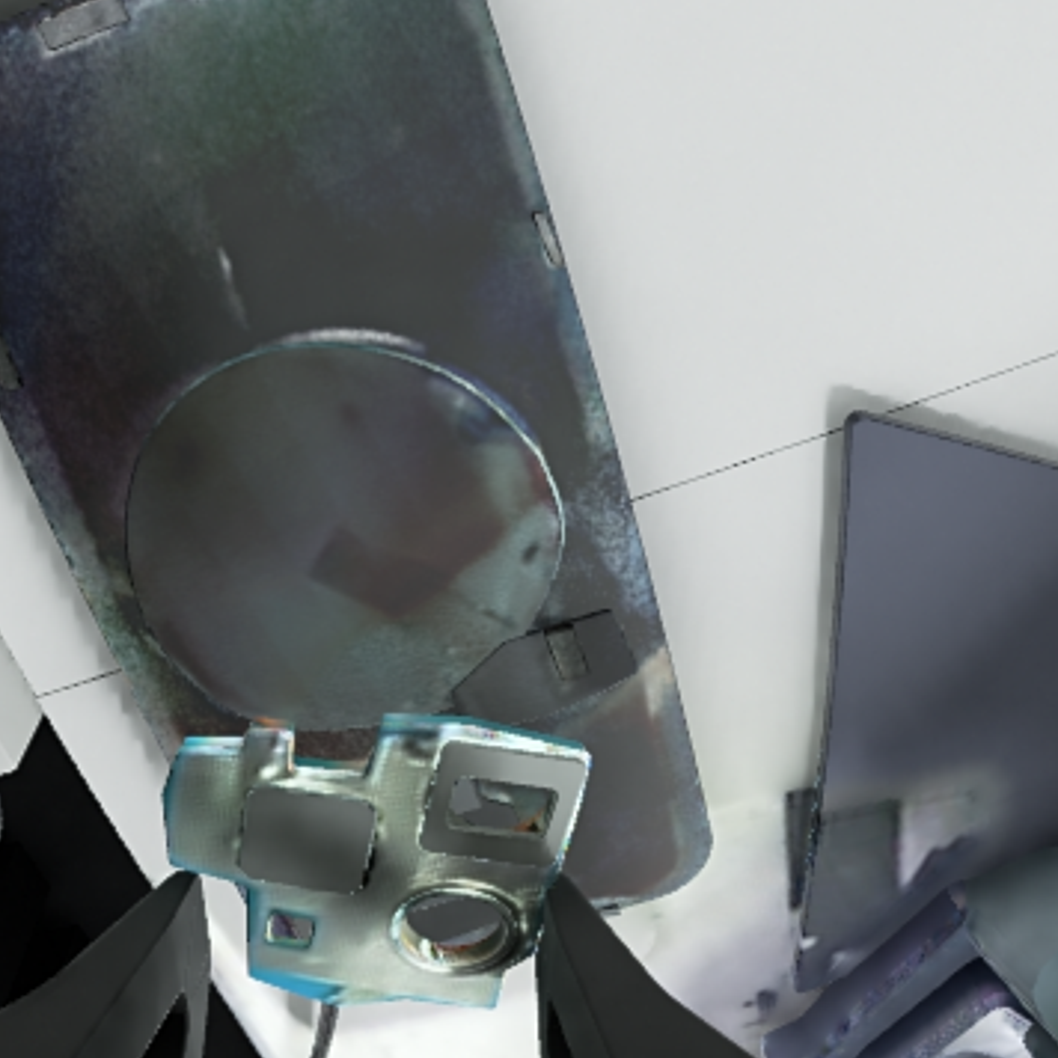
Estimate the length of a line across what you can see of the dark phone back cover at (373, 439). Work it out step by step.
Actual span ≈ 7.6 cm
Edge pixels: (59, 544), (594, 366)
Span in pixels = √((594 − 59)² + (544 − 366)²) = 564 px
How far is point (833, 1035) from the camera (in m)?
0.20
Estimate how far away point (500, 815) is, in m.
0.18
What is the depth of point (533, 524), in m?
0.16
